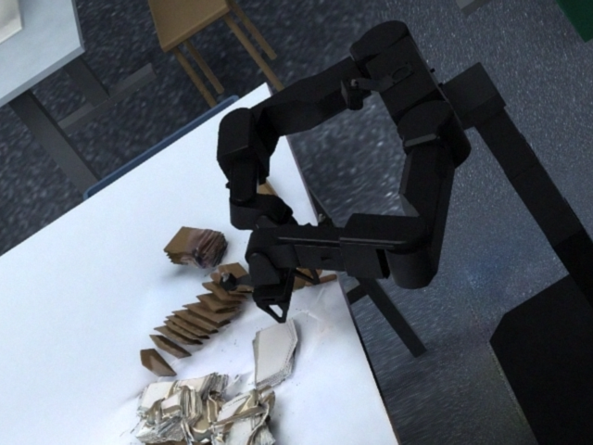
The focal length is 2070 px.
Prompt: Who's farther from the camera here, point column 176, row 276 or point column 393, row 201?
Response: Probably point column 393, row 201.

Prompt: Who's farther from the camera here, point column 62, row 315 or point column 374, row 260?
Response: Probably point column 62, row 315.

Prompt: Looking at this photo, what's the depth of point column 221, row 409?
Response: I'd estimate 4.15 m.

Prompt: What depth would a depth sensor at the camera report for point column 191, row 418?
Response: It's 4.17 m away.

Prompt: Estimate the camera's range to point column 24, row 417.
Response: Its depth is about 4.64 m.

